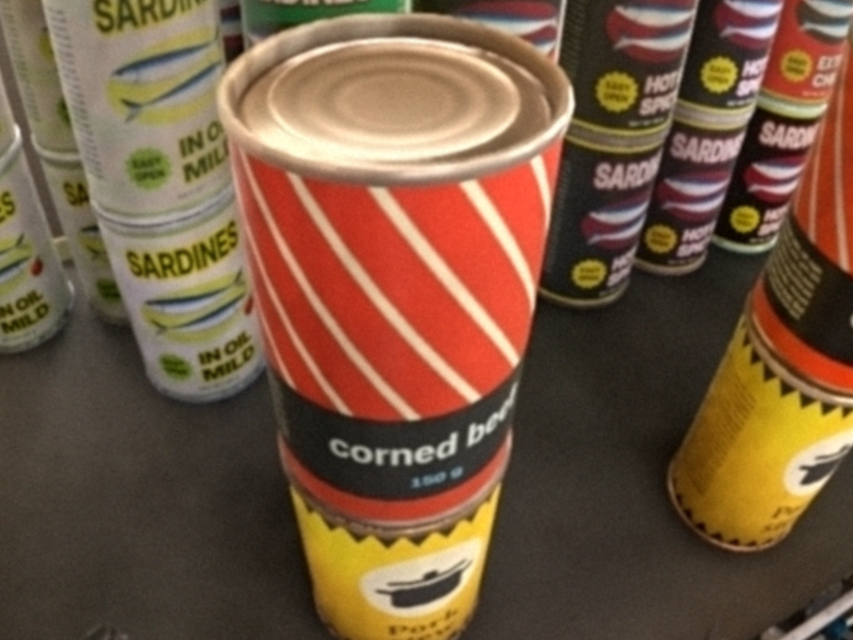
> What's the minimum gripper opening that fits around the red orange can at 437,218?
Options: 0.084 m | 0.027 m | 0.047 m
0.047 m
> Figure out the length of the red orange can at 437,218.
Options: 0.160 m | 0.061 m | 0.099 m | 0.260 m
0.099 m
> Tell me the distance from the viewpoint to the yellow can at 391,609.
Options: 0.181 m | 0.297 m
0.181 m
